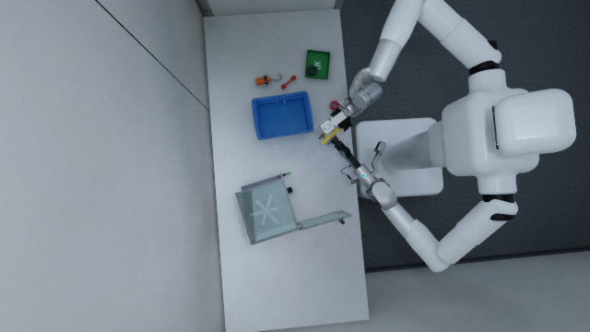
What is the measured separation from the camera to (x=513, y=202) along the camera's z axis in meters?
0.928

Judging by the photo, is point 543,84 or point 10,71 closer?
point 10,71

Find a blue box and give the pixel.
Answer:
[270,120]

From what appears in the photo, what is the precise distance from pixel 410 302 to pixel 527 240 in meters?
1.252

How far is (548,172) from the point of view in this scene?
2188 millimetres

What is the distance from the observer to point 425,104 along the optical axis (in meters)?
2.180

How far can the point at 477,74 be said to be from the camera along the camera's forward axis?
0.960 meters

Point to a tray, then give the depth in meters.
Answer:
[320,57], 1.404 meters

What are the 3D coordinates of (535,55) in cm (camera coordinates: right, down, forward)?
(172.8, -79.3, 223.6)

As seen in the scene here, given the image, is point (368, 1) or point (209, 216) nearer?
point (209, 216)

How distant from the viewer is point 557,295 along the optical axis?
4.722 feet

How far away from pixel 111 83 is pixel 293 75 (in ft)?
3.044

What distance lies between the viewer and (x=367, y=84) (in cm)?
102.8

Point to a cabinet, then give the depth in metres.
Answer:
(278, 218), 1.106 metres

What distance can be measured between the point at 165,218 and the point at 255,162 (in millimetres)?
626

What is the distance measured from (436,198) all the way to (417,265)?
470 millimetres

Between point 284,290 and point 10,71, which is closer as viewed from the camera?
point 10,71

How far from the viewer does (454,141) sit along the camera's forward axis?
102.6 centimetres

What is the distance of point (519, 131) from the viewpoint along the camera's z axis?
737 millimetres

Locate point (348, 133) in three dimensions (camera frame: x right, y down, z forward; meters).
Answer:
(0.242, -0.147, 1.394)
